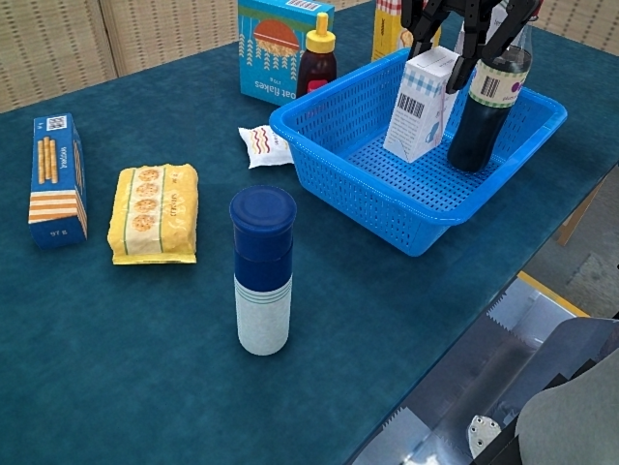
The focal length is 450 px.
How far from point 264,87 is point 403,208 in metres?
0.42

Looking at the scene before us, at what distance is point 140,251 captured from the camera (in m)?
0.48

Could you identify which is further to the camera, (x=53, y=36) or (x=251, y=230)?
(x=53, y=36)

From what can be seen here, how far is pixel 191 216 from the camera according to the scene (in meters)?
0.50

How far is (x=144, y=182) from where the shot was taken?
20.74 inches

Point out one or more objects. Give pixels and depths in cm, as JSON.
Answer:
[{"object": "white milk carton", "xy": [421, 108], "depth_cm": 46.1}, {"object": "soda bottle", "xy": [484, 95], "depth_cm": 57.5}, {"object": "long blue box", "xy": [62, 174], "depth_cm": 53.6}]

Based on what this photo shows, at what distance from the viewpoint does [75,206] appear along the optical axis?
1.640ft

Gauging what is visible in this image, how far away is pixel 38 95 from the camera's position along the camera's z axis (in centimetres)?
120.3

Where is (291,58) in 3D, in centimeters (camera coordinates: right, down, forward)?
(-2.8, -27.2, 69.8)

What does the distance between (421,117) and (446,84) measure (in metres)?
0.04

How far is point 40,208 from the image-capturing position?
494 mm

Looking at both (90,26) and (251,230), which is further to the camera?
(90,26)

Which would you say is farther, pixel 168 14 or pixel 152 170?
pixel 168 14

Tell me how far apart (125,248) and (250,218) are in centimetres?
22.2

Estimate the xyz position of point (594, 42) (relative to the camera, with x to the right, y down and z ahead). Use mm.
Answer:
(813, -543, 1274)

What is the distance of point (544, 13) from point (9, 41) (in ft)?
4.80

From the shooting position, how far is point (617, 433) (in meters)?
0.28

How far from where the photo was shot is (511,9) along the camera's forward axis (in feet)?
1.28
